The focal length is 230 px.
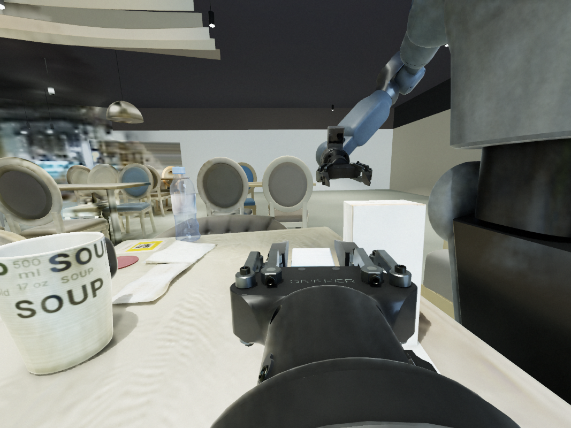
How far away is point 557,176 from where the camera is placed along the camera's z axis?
0.706 ft

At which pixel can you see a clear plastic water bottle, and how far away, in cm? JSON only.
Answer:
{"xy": [182, 204], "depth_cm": 65.8}

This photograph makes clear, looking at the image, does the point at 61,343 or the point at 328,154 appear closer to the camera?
the point at 61,343

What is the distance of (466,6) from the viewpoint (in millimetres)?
248

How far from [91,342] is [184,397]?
0.134m

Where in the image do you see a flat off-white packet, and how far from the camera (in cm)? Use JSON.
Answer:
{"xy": [148, 288], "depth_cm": 40.5}

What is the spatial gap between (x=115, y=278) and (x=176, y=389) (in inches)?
13.22

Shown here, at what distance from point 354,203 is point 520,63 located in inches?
7.72

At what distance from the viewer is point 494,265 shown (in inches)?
11.23

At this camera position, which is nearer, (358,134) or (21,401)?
(21,401)

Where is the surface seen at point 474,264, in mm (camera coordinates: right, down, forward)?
(264, 69, 315)

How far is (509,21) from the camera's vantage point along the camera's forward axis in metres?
0.213

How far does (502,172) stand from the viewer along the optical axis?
26.2 centimetres

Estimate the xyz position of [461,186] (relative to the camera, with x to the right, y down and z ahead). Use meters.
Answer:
(0.263, -0.041, 0.339)

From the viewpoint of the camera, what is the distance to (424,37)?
0.449 m

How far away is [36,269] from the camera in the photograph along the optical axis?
0.226m

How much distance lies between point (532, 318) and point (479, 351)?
0.072 meters

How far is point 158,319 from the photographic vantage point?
333 mm

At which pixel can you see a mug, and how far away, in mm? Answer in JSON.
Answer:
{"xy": [56, 306], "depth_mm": 237}

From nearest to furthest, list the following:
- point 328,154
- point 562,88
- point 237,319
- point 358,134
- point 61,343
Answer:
point 237,319
point 562,88
point 61,343
point 328,154
point 358,134

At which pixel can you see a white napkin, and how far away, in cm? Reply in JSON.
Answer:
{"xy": [164, 256], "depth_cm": 55.3}
